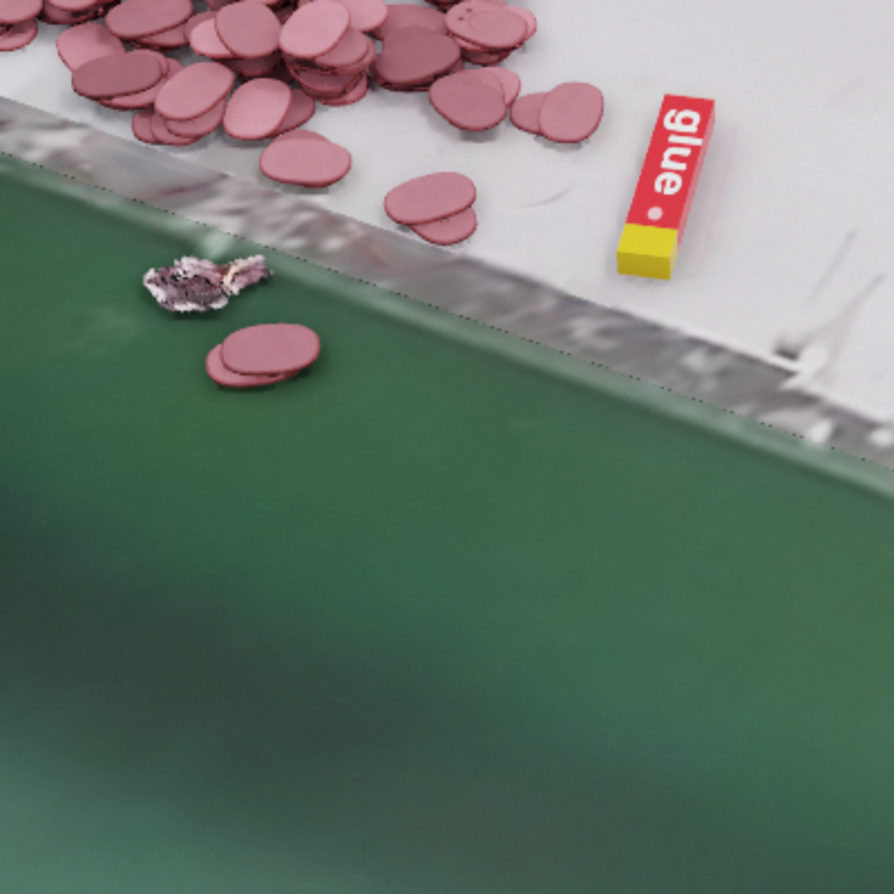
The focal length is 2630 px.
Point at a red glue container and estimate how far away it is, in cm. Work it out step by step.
Location: (678, 117)
Edge pixels: (639, 178), (694, 194)
Apparent size = sqrt((694 - 639)**2 + (194 - 178)**2) = 57 px
True size ~ 2.2 cm
Depth = focal length * true size / apparent size = 2630 * 2.2 / 57 = 101.5 cm
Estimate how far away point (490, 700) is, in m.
0.837
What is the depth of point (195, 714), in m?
0.834
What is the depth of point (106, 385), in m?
0.929
